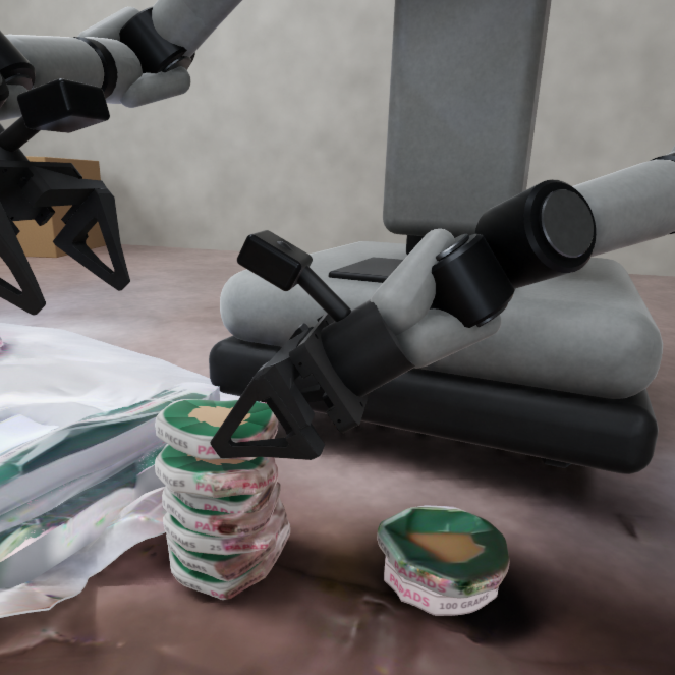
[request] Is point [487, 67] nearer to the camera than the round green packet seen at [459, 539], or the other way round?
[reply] the round green packet seen at [459, 539]
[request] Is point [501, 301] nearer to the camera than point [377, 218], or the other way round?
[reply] point [501, 301]
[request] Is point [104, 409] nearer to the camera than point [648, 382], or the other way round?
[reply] point [648, 382]
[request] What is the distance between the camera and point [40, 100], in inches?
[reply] 14.3 inches
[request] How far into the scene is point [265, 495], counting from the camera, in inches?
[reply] 16.2 inches
